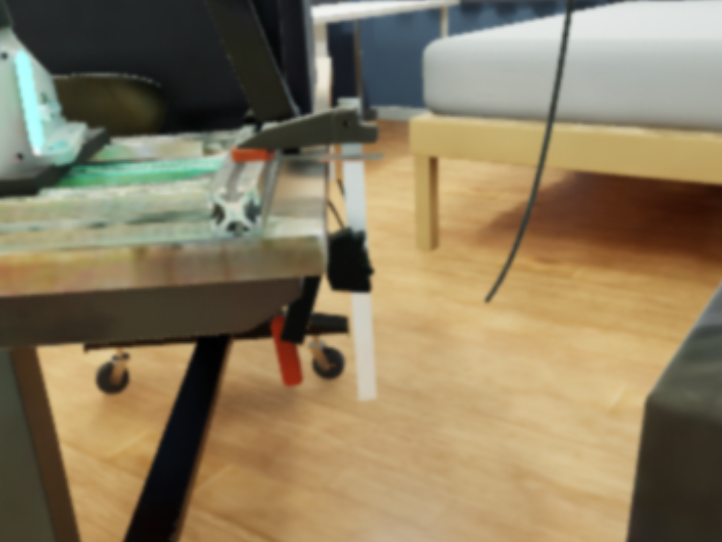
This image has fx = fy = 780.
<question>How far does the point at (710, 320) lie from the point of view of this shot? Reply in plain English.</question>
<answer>The depth is 127 cm.</answer>
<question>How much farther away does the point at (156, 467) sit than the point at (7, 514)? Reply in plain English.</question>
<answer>Just about 62 cm.</answer>
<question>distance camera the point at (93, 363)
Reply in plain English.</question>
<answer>Around 199 cm.</answer>
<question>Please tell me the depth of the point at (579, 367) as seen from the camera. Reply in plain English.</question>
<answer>Estimated at 186 cm.</answer>
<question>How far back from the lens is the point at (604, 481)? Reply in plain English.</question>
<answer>The camera is 144 cm from the point at (604, 481).</answer>
